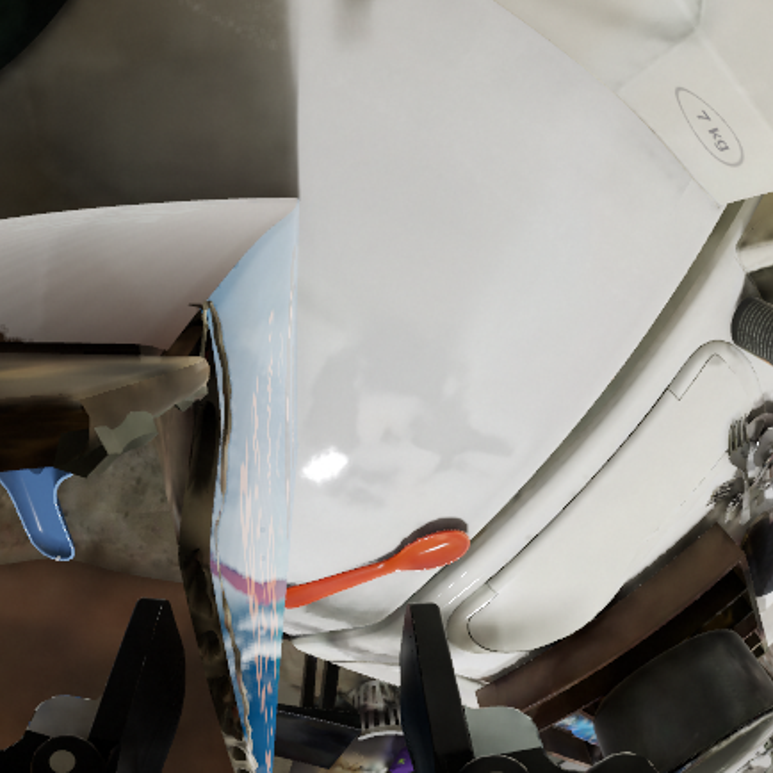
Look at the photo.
wrist camera vertical offset from the gripper's centerline to the point at x=544, y=212
Roughly is fine.
0.08 meters up
State whether the black can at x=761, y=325 appears left or right of the gripper.
right
How far is the fingertip position from the orange spoon @ x=458, y=544? Roughly is fine.
0.28 meters
